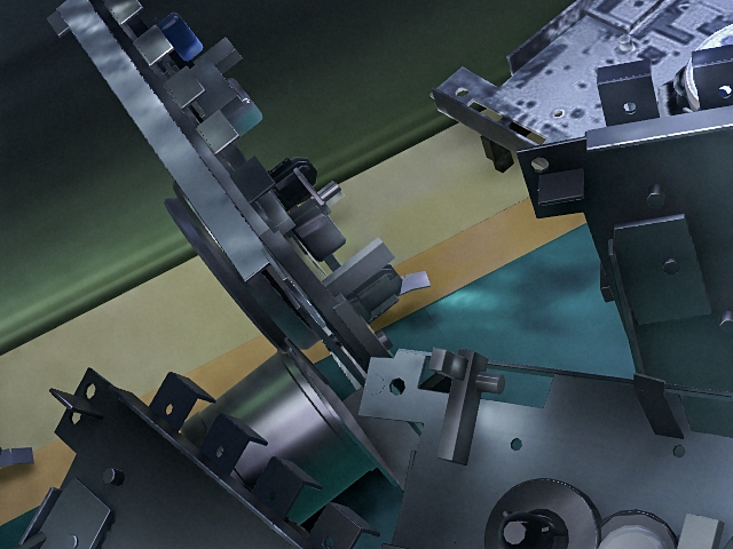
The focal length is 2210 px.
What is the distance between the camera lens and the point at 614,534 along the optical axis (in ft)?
1.241

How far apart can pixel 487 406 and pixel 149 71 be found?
100mm

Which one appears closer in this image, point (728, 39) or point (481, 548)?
point (481, 548)

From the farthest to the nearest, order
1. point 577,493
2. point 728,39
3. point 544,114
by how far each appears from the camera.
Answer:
1. point 544,114
2. point 728,39
3. point 577,493

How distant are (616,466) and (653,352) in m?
0.037

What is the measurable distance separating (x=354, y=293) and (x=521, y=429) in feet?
0.207

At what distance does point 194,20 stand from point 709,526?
0.284 meters

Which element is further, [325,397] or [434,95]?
[434,95]

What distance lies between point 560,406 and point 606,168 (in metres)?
0.043

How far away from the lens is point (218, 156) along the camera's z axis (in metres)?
0.400

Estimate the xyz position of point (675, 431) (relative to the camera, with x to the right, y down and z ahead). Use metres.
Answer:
(0.053, 0.027, 0.379)

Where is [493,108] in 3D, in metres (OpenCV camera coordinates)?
(0.029, -0.039, 0.511)

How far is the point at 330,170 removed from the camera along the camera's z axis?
1.803 feet

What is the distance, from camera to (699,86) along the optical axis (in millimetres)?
386

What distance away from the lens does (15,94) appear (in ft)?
1.993

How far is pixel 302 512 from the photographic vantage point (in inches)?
17.29

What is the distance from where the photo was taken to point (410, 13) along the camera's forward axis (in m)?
0.586

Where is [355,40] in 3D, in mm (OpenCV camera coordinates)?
(-3, -62, 584)

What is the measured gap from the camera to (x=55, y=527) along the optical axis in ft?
1.395

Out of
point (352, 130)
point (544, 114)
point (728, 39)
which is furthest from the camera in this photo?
point (352, 130)

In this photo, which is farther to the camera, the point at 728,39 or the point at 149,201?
the point at 149,201

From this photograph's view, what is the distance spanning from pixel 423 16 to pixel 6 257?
12.6 centimetres

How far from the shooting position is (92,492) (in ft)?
1.385
